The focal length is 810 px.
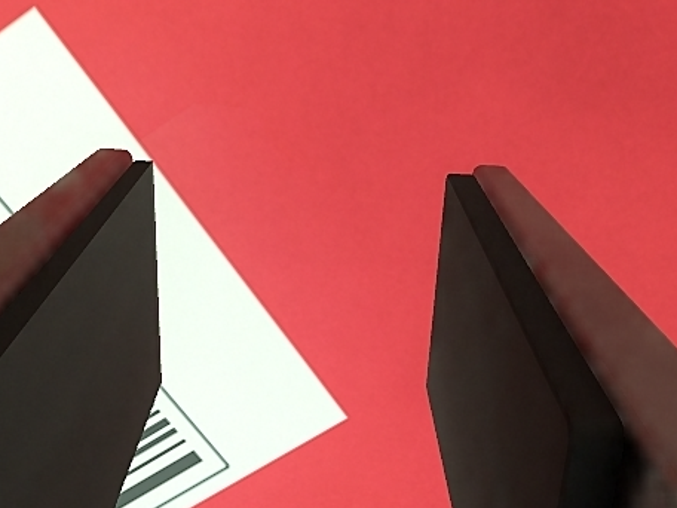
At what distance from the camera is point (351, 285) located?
0.18 meters

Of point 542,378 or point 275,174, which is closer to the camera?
point 542,378

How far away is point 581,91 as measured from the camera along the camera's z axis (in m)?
0.16

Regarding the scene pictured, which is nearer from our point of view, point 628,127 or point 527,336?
point 527,336

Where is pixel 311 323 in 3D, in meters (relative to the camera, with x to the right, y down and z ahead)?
(-0.006, 0.015, 0.181)

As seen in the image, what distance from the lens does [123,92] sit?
162 mm

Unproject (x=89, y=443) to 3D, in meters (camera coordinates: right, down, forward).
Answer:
(-0.021, 0.016, 0.069)

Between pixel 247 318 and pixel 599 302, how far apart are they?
0.13m

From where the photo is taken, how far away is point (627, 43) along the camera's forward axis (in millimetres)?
159

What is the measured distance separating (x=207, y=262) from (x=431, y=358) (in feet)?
0.29

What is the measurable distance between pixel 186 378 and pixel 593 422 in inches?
5.94

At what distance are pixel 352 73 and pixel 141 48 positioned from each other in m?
0.04

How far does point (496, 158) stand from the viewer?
16.8 centimetres

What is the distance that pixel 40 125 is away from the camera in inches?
6.48

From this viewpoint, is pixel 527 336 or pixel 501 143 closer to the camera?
pixel 527 336

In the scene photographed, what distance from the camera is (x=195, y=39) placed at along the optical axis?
158 millimetres

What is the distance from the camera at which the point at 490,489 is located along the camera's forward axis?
0.207 feet

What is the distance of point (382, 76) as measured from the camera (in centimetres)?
16.1

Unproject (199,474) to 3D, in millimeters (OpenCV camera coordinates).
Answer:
(-33, 53, 196)

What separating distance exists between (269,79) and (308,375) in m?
0.07
